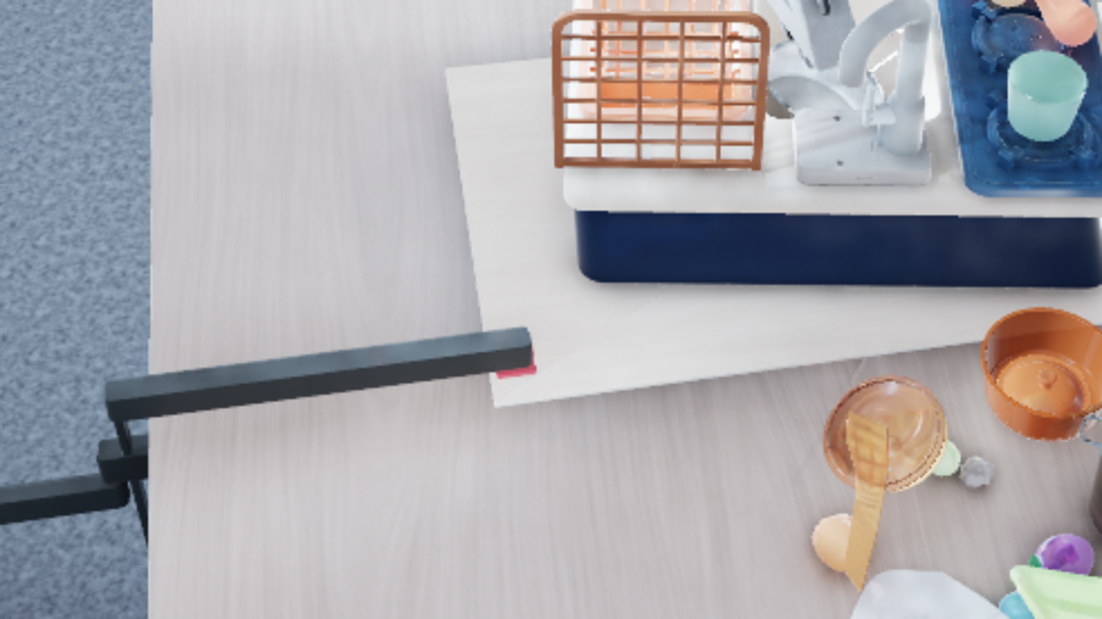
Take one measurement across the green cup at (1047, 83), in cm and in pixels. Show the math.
Actual size ≈ 6.3 cm
Edge pixels: (1047, 52), (1047, 141)
Size in pixels = 141 − 52 = 89 px
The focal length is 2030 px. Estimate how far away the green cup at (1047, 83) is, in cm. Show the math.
Distance = focal length × actual size ÷ size in pixels = 2030 × 6.3 ÷ 89 = 143.7 cm
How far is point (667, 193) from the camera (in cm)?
138.9
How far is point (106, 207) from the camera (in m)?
2.491
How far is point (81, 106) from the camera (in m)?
2.620
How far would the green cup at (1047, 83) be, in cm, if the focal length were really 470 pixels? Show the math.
Distance = focal length × actual size ÷ size in pixels = 470 × 6.3 ÷ 89 = 33.3 cm
